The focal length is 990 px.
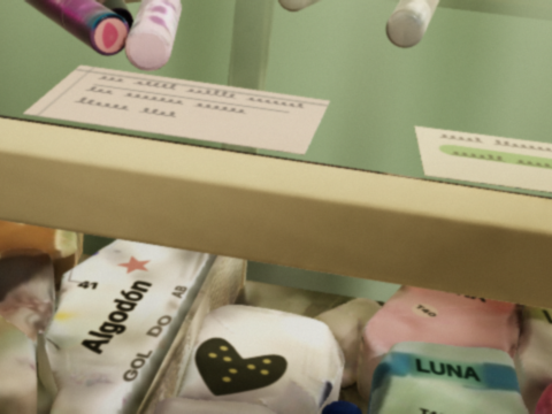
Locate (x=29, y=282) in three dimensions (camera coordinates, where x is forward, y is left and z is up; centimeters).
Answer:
(67.9, 17.0, -5.2)

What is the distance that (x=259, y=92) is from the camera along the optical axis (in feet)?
1.179

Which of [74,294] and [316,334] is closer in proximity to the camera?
[316,334]

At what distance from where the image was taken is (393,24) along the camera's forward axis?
43.5 cm

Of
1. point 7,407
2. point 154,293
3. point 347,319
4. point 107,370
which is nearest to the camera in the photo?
point 7,407

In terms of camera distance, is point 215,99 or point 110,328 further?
point 110,328

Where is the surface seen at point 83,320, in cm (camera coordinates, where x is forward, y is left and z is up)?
(63.5, 12.4, -7.3)

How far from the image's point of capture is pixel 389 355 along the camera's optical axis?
0.572 m

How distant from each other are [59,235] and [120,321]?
116mm

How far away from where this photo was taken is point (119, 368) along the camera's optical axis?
0.591 meters

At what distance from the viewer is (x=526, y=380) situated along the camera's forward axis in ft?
1.966

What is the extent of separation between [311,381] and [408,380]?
5.5 cm

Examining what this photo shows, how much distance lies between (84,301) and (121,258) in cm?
5.5

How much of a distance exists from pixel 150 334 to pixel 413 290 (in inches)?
7.28

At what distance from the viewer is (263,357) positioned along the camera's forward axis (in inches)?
22.83

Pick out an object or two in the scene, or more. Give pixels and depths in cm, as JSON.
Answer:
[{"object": "pale pink paper note", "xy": [177, 99], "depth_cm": 34.5}, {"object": "pale pink lip balm", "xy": [152, 38], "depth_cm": 36.9}, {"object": "small card", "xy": [500, 162], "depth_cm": 31.8}]

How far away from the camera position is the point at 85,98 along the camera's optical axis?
337 mm

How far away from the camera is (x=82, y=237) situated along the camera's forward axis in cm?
76.4
